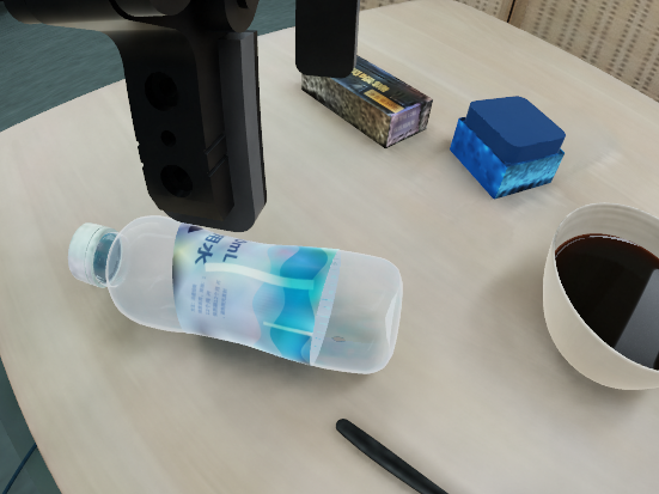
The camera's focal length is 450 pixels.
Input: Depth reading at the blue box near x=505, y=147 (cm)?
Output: 28.4 cm
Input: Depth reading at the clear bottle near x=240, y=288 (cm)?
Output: 19.1 cm
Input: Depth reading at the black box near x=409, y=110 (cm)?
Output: 32.8 cm
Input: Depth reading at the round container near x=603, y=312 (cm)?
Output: 20.6 cm
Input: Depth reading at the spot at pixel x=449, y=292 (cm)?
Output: 25.6 cm
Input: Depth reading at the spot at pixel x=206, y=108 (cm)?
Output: 6.5 cm
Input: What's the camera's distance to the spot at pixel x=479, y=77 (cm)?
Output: 43.8 cm
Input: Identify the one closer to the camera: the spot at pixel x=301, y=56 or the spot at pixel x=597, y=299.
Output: the spot at pixel x=301, y=56
